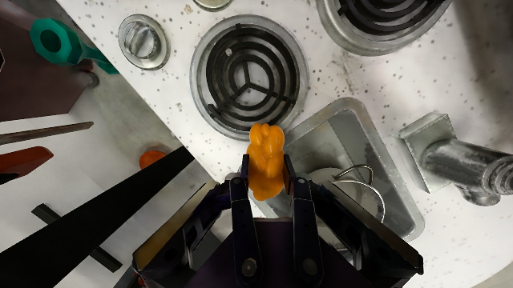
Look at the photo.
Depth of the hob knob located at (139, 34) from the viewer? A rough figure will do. 0.15 m.
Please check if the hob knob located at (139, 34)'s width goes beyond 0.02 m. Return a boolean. True
